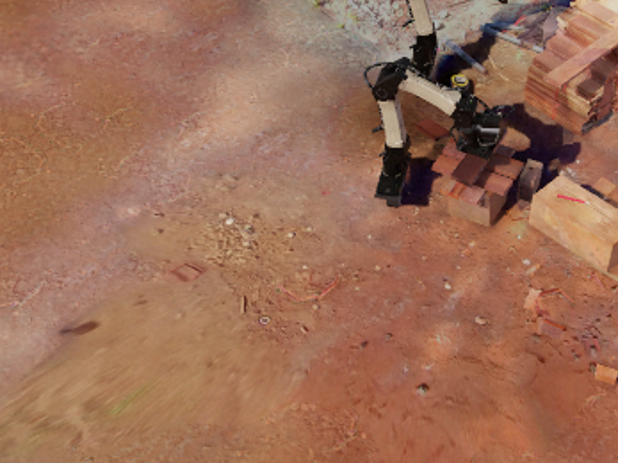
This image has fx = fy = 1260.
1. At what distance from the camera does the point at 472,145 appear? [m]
3.80 m
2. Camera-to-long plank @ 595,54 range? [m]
4.07 m
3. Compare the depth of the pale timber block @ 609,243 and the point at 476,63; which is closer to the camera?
the pale timber block @ 609,243
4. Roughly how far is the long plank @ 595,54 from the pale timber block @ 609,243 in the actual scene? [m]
0.68 m
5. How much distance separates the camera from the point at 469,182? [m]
3.82 m
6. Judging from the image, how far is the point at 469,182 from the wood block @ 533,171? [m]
0.32 m
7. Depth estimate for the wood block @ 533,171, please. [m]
4.03 m
